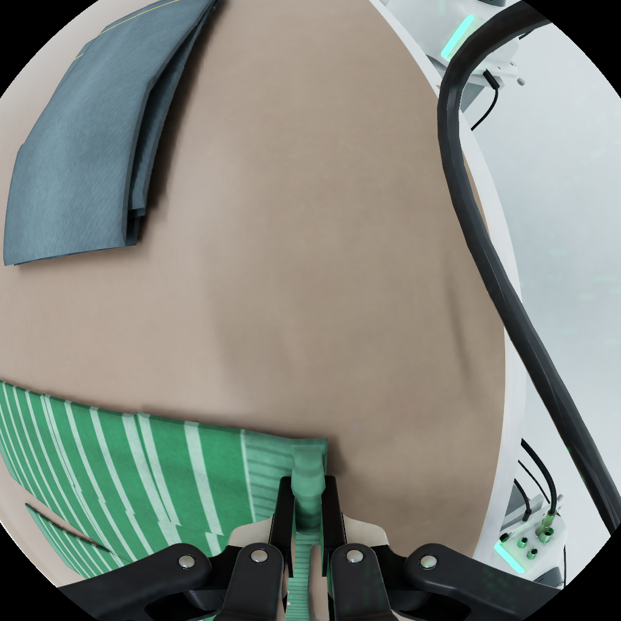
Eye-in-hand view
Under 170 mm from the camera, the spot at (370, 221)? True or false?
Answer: True
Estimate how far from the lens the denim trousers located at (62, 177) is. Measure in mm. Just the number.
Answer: 77
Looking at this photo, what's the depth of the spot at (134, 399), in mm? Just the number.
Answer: 101
